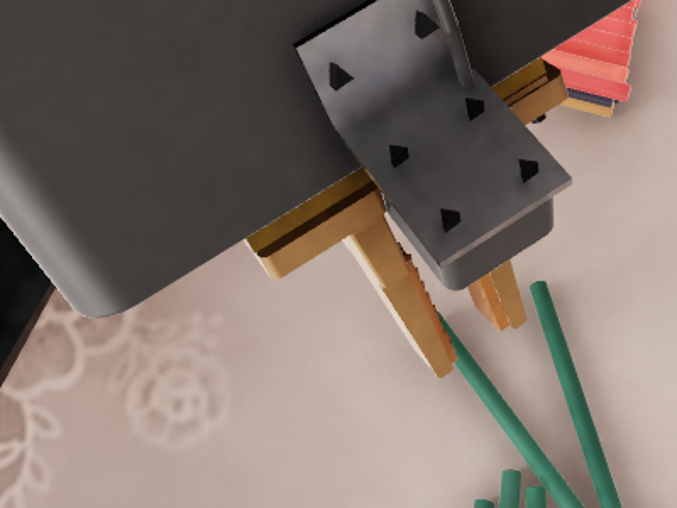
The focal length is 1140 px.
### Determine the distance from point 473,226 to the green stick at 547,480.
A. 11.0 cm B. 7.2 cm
A

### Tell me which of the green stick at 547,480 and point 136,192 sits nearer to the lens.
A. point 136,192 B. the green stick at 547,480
A

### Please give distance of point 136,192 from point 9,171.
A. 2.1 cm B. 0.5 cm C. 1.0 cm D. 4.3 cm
A

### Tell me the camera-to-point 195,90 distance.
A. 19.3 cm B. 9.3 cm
A

